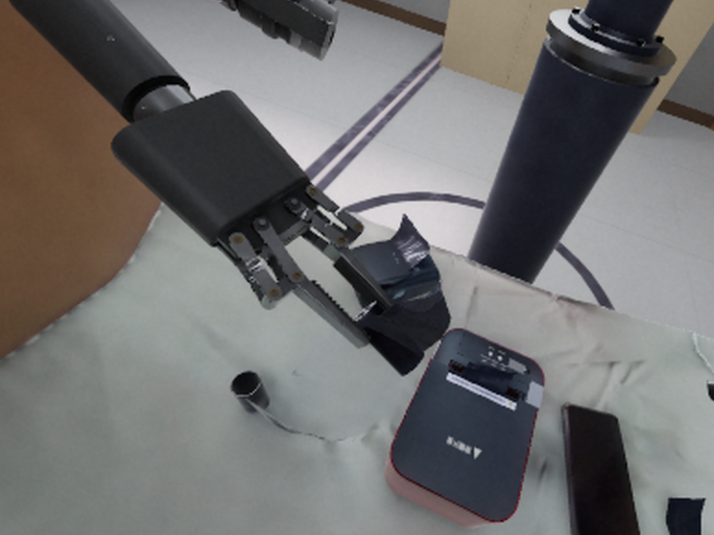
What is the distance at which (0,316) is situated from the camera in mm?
476

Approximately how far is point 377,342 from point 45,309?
16.14 inches

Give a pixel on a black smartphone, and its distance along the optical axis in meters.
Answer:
[607,523], 0.313 meters

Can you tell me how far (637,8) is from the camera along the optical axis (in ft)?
1.205

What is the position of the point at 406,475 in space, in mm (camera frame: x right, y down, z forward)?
(51, 176, 293)

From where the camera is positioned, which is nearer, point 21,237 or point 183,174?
point 183,174

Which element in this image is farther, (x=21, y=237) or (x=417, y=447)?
(x=21, y=237)

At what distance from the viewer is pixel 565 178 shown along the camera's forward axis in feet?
1.686

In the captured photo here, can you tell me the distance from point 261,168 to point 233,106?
0.050m

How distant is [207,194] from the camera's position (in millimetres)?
271

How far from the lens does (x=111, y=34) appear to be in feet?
0.928

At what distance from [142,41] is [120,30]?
11mm

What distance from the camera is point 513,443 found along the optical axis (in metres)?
0.298

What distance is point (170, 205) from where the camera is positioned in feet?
0.922

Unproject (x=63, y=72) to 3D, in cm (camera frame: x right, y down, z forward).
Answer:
(-27.6, -19.7, 47.3)

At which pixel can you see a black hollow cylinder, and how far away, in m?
[246,380], 0.424 m

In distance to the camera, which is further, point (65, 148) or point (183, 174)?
point (65, 148)

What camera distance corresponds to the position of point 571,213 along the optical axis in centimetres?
57.5

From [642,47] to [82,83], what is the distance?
664 mm
